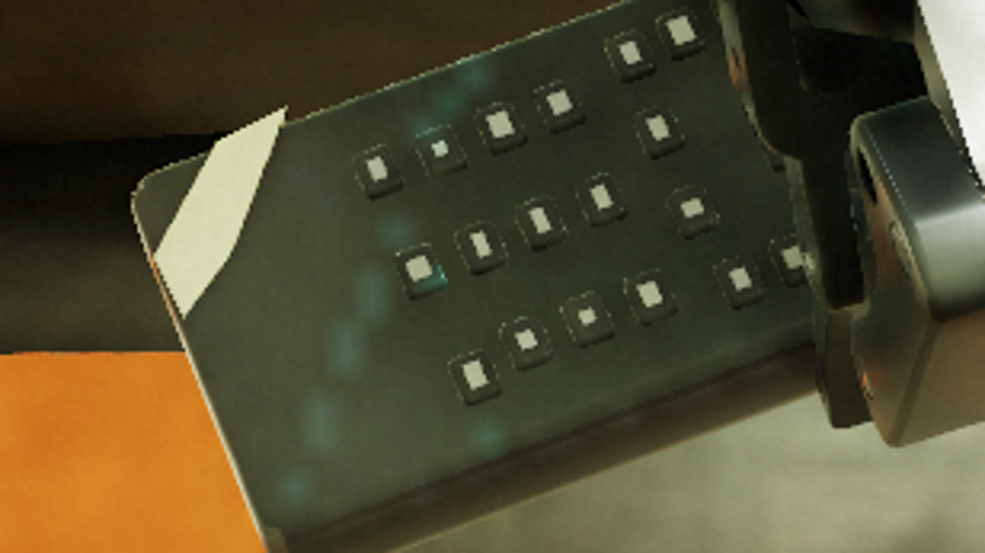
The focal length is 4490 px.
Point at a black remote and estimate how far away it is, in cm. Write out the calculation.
Location: (529, 337)
Edge pixels: (416, 76), (570, 485)
Span in the image = √((570 − 416)² + (485 − 76)²) = 437 px
Actual span ≈ 5.3 cm
Distance from the camera = focal length × actual span ÷ span in the image = 4490 × 5.3 ÷ 437 = 54.5 cm
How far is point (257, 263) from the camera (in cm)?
51.8
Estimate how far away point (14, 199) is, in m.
0.70
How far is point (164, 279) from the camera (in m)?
0.52
